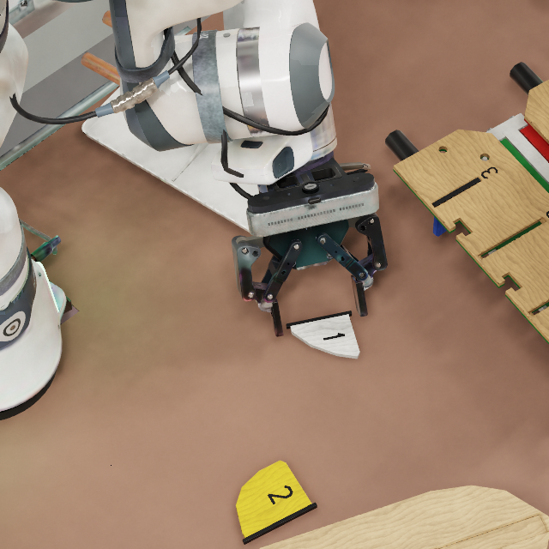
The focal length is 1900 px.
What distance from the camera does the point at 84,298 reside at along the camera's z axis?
191.0 cm

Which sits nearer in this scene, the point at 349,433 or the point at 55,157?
the point at 349,433

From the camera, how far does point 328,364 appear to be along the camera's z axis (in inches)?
73.24

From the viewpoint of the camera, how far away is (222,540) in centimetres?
175.7

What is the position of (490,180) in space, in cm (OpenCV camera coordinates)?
(21.1, -9.2, 185.6)

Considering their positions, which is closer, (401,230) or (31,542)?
(31,542)

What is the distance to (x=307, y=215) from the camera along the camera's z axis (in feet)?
5.628

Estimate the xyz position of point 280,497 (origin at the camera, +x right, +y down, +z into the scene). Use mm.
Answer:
(5, 208, 1774)

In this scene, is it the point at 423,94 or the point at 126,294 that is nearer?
the point at 126,294

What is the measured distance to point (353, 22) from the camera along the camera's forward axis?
2.106 meters

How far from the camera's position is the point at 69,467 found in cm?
180.3

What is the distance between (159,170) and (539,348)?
0.443 metres

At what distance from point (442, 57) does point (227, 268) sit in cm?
36.0

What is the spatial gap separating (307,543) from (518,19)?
0.732 meters

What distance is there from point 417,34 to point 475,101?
112 mm

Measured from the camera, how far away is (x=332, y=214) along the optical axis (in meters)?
1.722

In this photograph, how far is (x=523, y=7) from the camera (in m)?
2.114

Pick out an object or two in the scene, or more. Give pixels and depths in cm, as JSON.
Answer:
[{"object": "white fin-shaped panel", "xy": [317, 331], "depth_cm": 187.6}, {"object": "yellow slab", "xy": [274, 504], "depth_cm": 177.0}]
